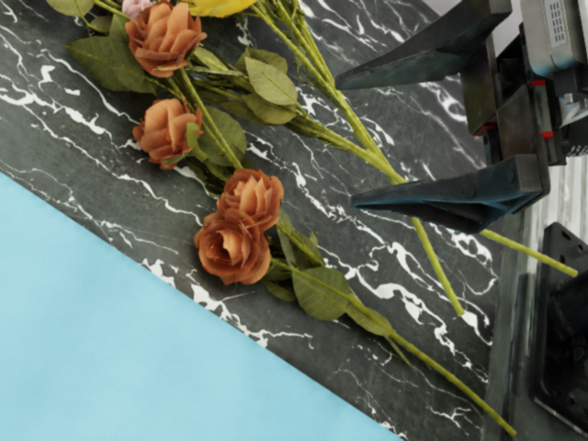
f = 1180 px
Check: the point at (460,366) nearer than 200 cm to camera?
yes
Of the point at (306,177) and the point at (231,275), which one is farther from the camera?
The point at (306,177), by depth.
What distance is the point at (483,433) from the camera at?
It's 86.4 cm away.
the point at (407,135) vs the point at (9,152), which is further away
I think the point at (407,135).
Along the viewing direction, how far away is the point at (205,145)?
It's roughly 80.6 cm from the lens.
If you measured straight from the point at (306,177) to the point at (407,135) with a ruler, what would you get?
Best guess: 15.0 cm.
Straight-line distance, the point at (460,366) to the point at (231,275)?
Estimated: 21.5 cm.
